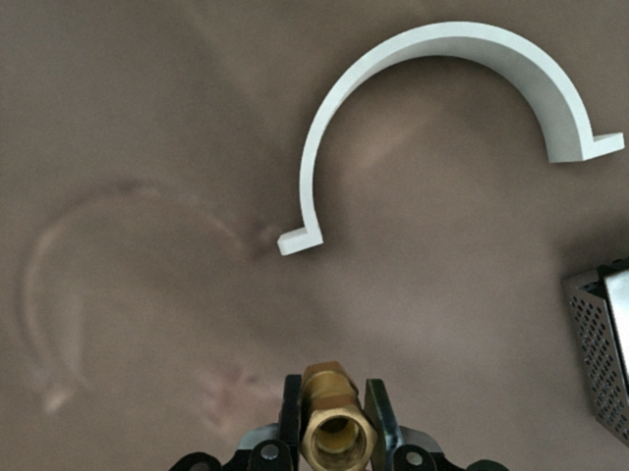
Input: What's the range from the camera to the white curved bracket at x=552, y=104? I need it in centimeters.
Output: around 18.5 cm
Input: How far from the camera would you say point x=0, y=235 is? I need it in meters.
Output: around 0.210 m
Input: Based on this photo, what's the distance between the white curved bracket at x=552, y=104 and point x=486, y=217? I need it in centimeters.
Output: around 7.0 cm
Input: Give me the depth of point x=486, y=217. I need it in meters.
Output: around 0.213 m
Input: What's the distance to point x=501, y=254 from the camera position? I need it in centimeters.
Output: around 21.7 cm
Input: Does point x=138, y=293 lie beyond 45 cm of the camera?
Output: no
